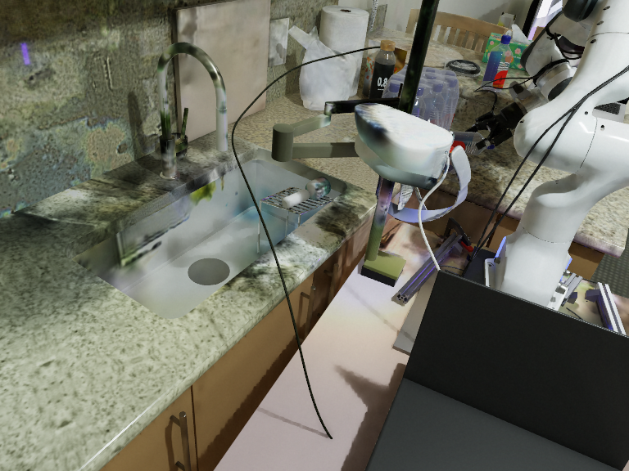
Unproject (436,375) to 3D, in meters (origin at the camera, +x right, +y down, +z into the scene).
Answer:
(0.193, 0.221, 0.771)

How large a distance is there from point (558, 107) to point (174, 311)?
937 millimetres

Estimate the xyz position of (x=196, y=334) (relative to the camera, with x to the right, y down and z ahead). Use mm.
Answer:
(-206, 172, 854)

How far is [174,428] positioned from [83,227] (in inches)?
18.52

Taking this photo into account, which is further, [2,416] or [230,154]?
[230,154]

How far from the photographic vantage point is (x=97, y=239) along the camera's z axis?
1.071 m

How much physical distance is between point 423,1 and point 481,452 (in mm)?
724

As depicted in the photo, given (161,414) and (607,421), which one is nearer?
(607,421)

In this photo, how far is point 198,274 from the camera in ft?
4.243

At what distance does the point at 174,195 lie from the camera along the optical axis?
1227 mm

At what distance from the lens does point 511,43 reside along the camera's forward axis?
1.889m

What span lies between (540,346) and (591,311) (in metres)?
0.530

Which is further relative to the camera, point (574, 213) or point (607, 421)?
point (574, 213)

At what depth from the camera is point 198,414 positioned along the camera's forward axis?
960 millimetres

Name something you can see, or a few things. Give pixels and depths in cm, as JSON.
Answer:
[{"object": "white vr headset", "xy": [386, 141], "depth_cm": 85.5}]

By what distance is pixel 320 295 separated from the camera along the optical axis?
1284mm

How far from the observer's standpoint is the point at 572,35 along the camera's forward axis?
117.3 cm

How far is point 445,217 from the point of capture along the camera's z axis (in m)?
1.465
